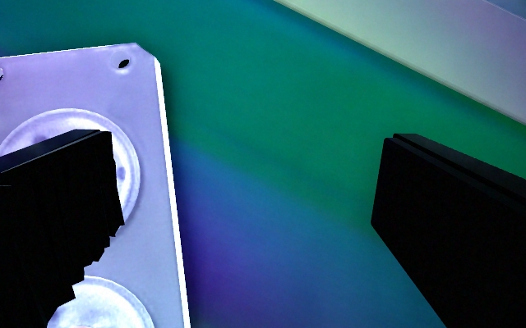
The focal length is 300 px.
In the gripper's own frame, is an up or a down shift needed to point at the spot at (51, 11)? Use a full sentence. In the tool frame, pointing straight at the spot at (51, 11) requires the gripper to move up.
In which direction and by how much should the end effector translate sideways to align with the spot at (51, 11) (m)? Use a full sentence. The TCP must translate sideways to align with the spot at (51, 11), by 0.083 m to the left.
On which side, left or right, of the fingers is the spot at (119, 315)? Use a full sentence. Horizontally, the spot at (119, 315) is offset from the gripper to the left.
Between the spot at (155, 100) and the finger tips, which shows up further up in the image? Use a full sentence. In the image, the spot at (155, 100) appears further up.
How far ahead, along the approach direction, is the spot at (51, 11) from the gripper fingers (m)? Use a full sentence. The approach depth from the fingertips to the spot at (51, 11) is about 0.066 m.
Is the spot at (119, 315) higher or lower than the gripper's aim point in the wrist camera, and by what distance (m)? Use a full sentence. Measured in the wrist cam image, the spot at (119, 315)'s vertical distance from the end effector's aim line is 0.055 m down.
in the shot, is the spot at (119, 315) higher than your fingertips No.
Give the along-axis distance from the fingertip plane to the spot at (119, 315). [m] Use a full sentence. Measured along the approach axis, the fingertips are short of the spot at (119, 315) by 0.008 m.
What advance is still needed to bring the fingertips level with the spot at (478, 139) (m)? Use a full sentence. The along-axis distance from the fingertips to the spot at (478, 139) works out to 0.043 m.
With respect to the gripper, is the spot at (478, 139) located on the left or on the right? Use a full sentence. To grasp the spot at (478, 139), the jaws have to slide right.
